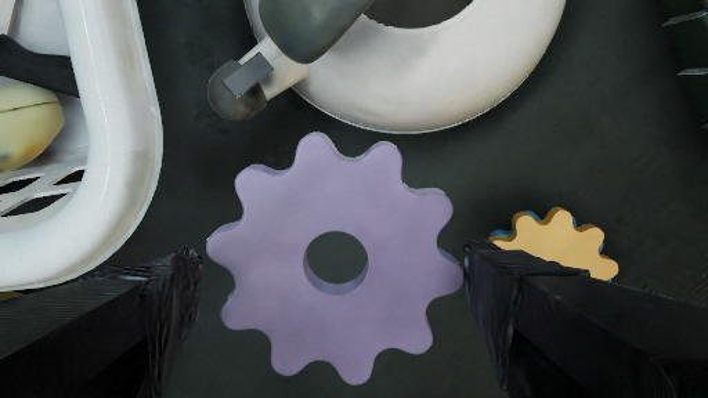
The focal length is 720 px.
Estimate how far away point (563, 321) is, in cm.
10.0
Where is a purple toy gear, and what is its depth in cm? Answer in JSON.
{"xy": [389, 213], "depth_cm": 14.4}
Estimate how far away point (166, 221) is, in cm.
30.5
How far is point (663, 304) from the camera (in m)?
0.098
